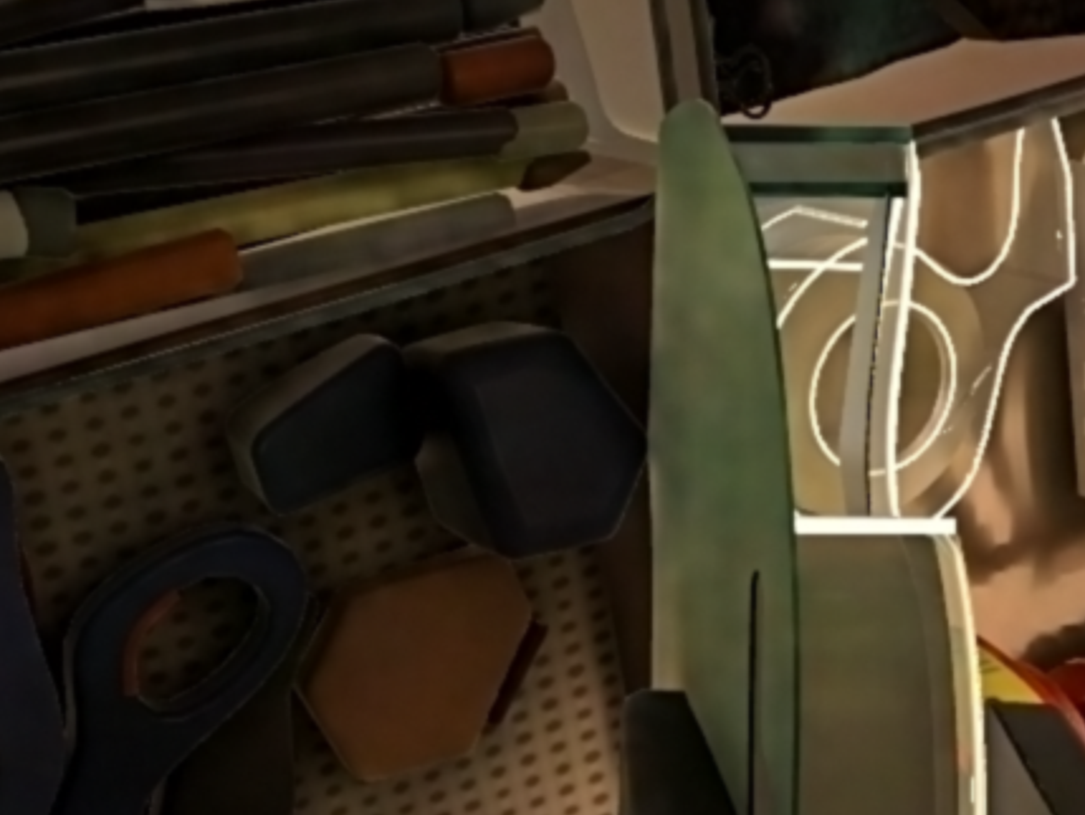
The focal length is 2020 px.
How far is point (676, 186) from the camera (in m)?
0.178
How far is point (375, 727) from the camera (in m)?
0.372
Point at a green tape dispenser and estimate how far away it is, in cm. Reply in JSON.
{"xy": [873, 742], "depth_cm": 16.1}
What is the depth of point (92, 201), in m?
0.318
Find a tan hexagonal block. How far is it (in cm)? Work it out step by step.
Location: (378, 702)
Edges: (301, 700), (525, 632)
Apparent span = √((525 - 301)² + (700 - 632)²) = 234 px
True span ≈ 4.5 cm
Depth = focal length · true span / apparent span = 2020 · 4.5 / 234 = 38.8 cm
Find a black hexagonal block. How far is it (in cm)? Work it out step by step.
Location: (496, 451)
Edges: (499, 321), (557, 551)
Apparent span = √((557 - 499)² + (551 - 321)²) = 237 px
True span ≈ 4.3 cm
Depth = focal length · true span / apparent span = 2020 · 4.3 / 237 = 36.6 cm
